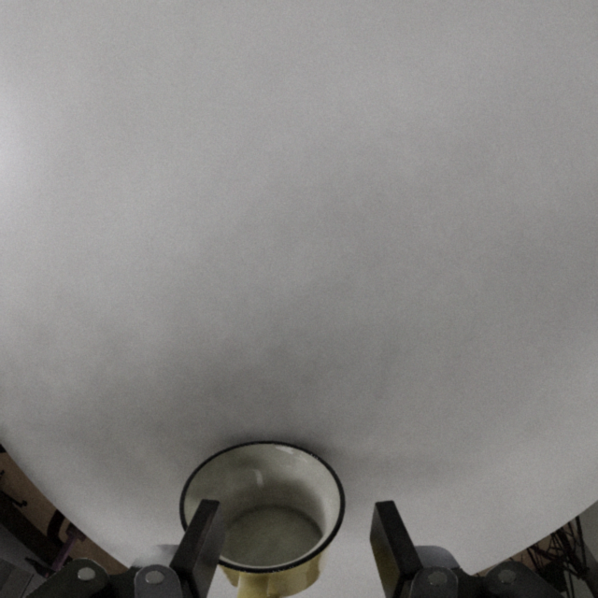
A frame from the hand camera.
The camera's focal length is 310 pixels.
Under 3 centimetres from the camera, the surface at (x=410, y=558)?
no
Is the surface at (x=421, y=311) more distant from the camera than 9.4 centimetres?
yes
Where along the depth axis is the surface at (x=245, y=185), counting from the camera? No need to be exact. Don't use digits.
fifteen centimetres
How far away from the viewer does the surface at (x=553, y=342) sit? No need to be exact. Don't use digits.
eighteen centimetres
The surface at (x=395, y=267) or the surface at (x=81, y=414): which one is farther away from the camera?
the surface at (x=81, y=414)
